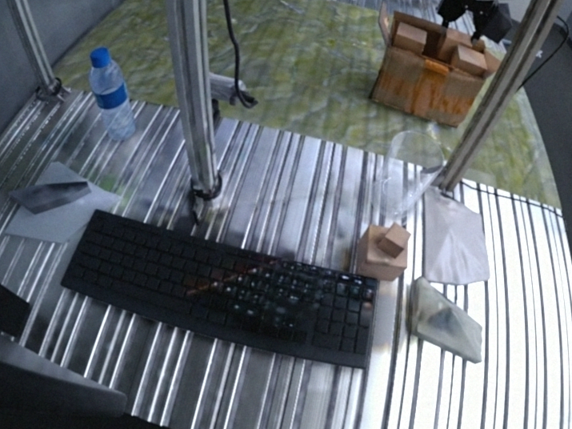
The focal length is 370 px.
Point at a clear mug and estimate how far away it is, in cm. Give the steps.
Position in the image: (419, 154)
Endpoints: (383, 162), (425, 189)
Size in the image = √((425 - 383)² + (189 - 162)²) = 50 px
True size ≈ 7.5 cm
Depth = focal length · true size / size in the image = 370 · 7.5 / 50 = 55.5 cm
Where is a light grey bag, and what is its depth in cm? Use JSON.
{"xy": [449, 224], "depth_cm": 57.8}
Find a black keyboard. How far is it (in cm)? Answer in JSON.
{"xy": [239, 308], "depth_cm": 46.4}
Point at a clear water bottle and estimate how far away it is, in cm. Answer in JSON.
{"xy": [112, 92], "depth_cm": 52.1}
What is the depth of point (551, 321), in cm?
51.4
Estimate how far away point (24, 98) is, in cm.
66.7
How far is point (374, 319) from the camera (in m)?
0.500
